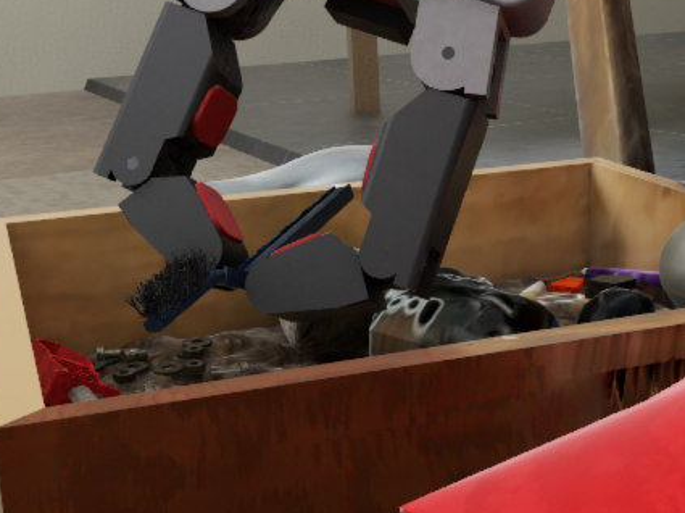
**Question:** How far is the blue brush at (192, 284) beyond point (121, 412) as seen from the camera? Use centimetres. Return JSON.
**Answer:** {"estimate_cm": 9.5}

**Question:** Say which is more distant from the camera: point (374, 499) or point (461, 505). Return JSON.
**Answer:** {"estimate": "point (374, 499)"}

**Question:** Which is farther away in this picture, point (92, 81) or point (458, 10)? Return JSON.
**Answer:** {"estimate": "point (92, 81)"}

